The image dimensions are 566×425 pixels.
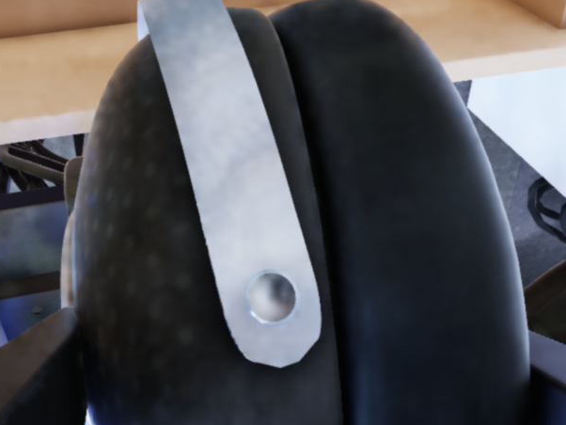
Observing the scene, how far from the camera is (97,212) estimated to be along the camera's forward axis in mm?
87

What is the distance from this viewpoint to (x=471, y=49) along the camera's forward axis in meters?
0.362

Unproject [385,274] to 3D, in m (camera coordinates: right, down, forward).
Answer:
(0.011, 0.007, 0.076)

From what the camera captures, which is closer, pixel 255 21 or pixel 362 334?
pixel 362 334

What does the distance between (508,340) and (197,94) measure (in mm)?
45

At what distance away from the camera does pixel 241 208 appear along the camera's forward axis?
73mm

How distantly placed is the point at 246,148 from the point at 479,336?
0.033m

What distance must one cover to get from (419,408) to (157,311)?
0.031 m

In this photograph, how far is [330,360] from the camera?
7.6 centimetres

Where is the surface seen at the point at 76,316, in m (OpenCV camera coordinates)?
(-0.031, 0.016, 0.097)

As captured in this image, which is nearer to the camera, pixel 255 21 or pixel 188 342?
pixel 188 342

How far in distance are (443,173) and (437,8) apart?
0.360 meters

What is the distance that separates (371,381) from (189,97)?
3.9 cm

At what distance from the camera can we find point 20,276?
333 millimetres

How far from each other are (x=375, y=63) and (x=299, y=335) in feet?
0.127

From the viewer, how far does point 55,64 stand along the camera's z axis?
0.351 m

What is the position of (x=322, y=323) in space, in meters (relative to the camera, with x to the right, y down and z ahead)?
(0.004, 0.012, 0.076)

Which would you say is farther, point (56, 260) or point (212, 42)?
point (56, 260)

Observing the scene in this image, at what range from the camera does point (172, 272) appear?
77 mm

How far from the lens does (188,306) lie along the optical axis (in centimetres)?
7.6

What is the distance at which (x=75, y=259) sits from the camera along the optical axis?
97mm

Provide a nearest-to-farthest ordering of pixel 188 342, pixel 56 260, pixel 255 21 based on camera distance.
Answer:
pixel 188 342 < pixel 255 21 < pixel 56 260

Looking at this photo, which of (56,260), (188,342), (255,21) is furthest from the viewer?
(56,260)
